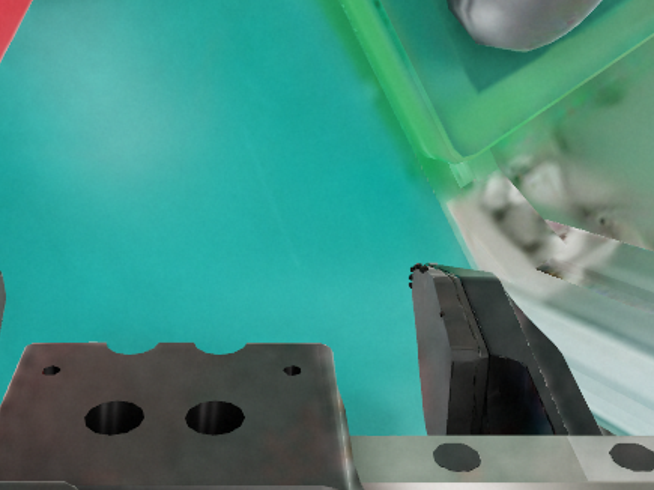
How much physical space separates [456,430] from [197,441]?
6.4 cm

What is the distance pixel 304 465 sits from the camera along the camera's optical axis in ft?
0.29

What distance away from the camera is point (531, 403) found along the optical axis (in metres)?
0.14

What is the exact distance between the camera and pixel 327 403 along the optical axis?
100 mm

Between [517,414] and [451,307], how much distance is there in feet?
0.07

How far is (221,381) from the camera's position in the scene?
0.10 metres

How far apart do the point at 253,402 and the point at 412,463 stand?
22 millimetres

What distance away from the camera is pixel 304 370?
105mm

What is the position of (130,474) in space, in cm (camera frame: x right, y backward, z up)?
(-1.8, -8.8, -2.1)

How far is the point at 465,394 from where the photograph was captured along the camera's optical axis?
14.5 centimetres

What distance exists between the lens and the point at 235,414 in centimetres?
9.9

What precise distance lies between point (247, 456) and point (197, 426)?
0.01m

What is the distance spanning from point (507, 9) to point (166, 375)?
22.2 centimetres

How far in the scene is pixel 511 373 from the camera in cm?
14.1

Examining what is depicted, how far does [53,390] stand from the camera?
0.326 feet

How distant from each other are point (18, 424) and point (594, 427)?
0.08m

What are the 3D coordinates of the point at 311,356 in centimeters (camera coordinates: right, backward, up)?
(-0.2, -10.7, -1.2)

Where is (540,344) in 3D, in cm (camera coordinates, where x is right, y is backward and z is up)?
(3.4, -15.7, -1.6)
